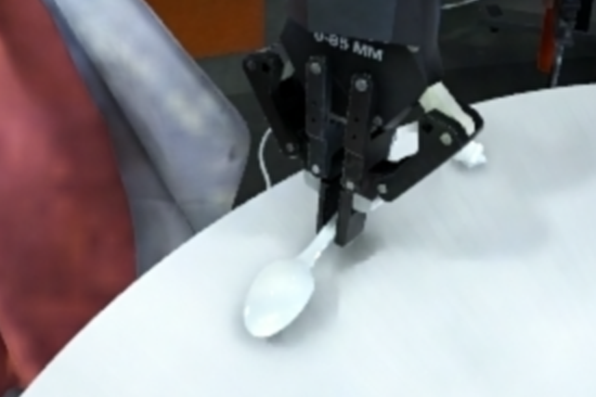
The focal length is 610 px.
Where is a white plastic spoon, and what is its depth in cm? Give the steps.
Position in the image: (274, 293)
Opposite edges: (245, 327), (327, 245)
Span in the image = √((327 − 245)² + (327 − 245)²) = 116 px
True span ≈ 6.3 cm
Distance = focal length × true span ÷ span in the image = 610 × 6.3 ÷ 116 = 33.1 cm
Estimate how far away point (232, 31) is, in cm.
183.7
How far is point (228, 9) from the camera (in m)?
1.93
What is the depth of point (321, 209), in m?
0.33
